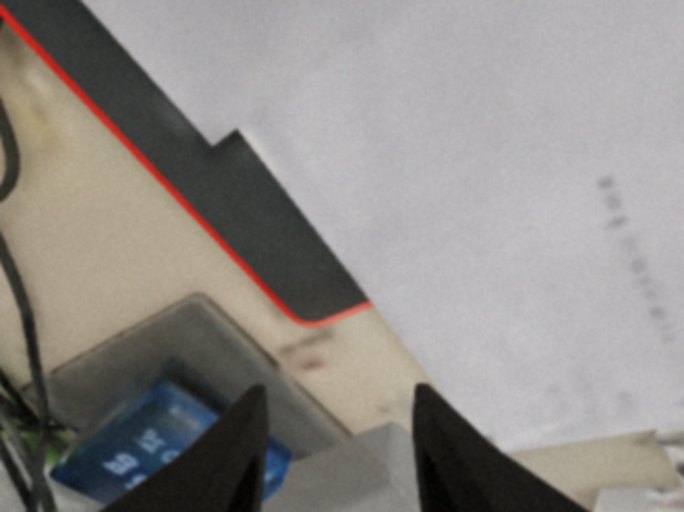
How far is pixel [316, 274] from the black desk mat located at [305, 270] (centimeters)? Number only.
0.5
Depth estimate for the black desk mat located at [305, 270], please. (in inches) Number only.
7.9
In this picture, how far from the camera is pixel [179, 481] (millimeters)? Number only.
66
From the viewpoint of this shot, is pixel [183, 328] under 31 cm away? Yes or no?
yes
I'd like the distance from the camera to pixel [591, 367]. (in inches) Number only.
7.8
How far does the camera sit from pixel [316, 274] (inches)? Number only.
7.9
